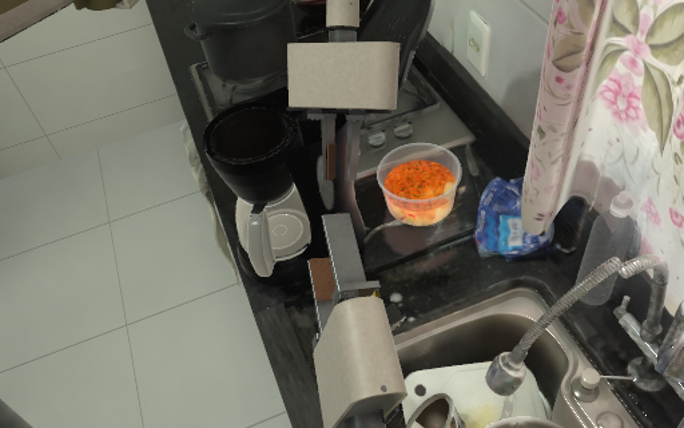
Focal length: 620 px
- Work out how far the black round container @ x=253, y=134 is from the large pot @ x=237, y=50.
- 44.8 centimetres
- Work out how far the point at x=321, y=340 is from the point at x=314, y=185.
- 45.3 centimetres
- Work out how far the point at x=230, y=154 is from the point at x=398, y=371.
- 62.9 centimetres
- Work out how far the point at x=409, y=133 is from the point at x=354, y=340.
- 91.9 centimetres
